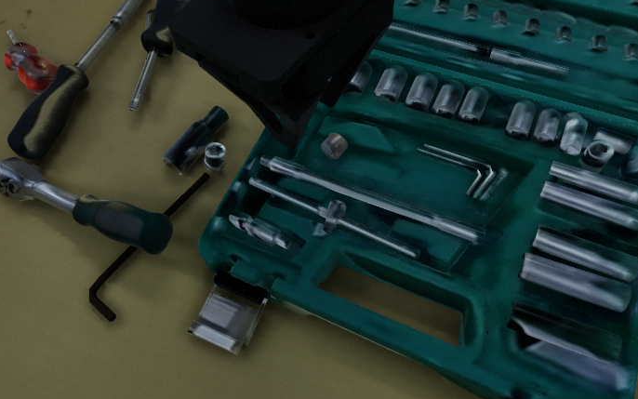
Input: Depth check: which is nearer the camera, the spot at pixel (340,33) or the ratchet wrench located at (122,220)?
Output: The spot at pixel (340,33)
Input: Tell me the distance from the viewpoint to the universal joint located at (237,219).
Output: Approx. 32.0 cm
Input: Which one is less deep in the scene, the extension bar located at (276,163) or the deep socket located at (581,287)?
Output: The deep socket
Input: Camera-to-spot at pixel (461,63) range?
Output: Approx. 37.0 cm
Input: Which is nearer to us in this shot, the spot at pixel (495,320) or the spot at pixel (503,64)?
Output: The spot at pixel (495,320)
